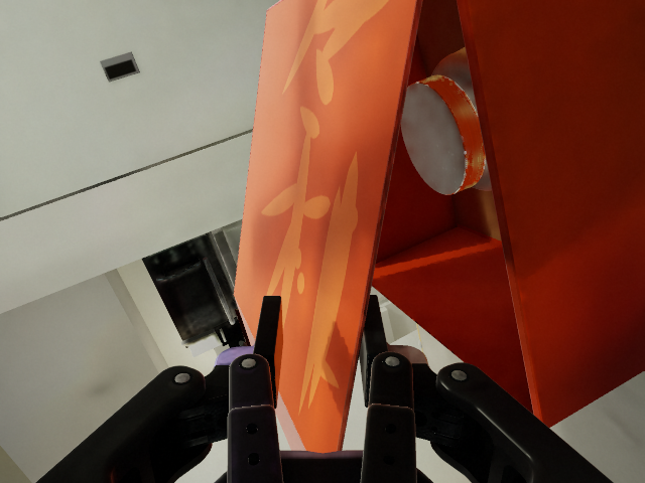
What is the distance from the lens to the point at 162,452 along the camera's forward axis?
0.148 m

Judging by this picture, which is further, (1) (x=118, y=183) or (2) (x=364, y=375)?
(1) (x=118, y=183)

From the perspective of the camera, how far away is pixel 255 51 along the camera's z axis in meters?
1.747

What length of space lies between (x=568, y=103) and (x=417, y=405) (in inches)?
4.45

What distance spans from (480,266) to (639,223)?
15.1 centimetres

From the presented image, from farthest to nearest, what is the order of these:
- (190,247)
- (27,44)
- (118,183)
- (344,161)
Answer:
(190,247), (118,183), (27,44), (344,161)

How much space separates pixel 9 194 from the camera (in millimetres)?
1643

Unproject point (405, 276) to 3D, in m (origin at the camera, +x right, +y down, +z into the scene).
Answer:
(0.059, 0.025, 0.364)

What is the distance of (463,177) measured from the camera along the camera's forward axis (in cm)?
25.9

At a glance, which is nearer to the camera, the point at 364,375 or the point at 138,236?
the point at 364,375

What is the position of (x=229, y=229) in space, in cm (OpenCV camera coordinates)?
(-37.5, -4.7, 204.8)

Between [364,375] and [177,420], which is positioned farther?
[364,375]

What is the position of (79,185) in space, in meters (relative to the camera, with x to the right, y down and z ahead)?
(-0.817, -0.188, 1.709)

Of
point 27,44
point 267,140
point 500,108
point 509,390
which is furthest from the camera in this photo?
point 27,44

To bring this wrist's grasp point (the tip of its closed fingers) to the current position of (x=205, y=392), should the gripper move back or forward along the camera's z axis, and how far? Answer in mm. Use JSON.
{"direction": "back", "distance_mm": 47}

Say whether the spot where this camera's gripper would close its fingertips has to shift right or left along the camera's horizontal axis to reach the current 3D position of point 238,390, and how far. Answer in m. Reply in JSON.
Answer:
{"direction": "left", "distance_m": 0.023}

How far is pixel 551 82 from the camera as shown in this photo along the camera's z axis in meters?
0.169

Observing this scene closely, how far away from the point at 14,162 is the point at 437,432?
180.4 centimetres

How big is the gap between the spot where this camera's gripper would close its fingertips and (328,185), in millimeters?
53

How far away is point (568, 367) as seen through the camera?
0.206 meters

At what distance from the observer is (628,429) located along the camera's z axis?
321mm

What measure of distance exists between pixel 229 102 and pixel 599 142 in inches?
67.54

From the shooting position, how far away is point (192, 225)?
191.2 centimetres

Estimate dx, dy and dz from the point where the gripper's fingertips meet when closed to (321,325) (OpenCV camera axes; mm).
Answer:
(0, 5, 8)

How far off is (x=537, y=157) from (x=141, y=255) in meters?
1.866

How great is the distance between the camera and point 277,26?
0.995ft

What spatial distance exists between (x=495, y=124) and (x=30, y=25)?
5.614ft
